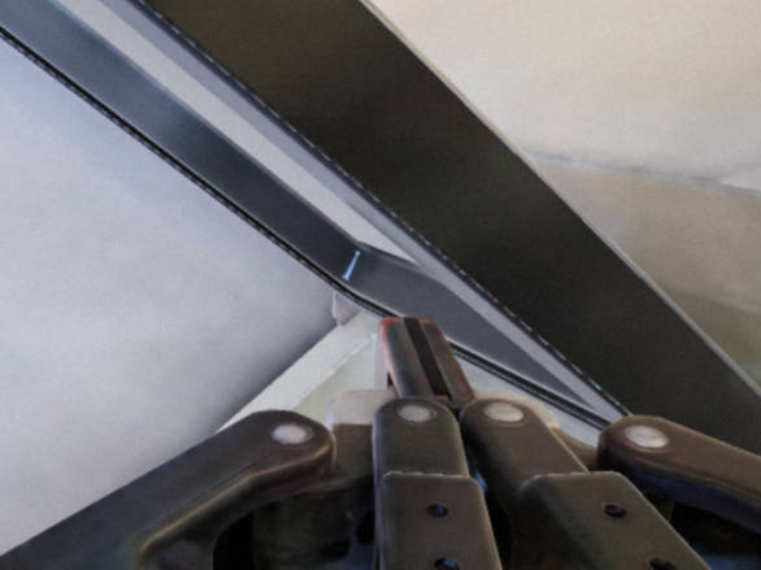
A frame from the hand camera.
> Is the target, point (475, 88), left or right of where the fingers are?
right
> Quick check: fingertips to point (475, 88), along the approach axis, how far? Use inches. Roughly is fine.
12
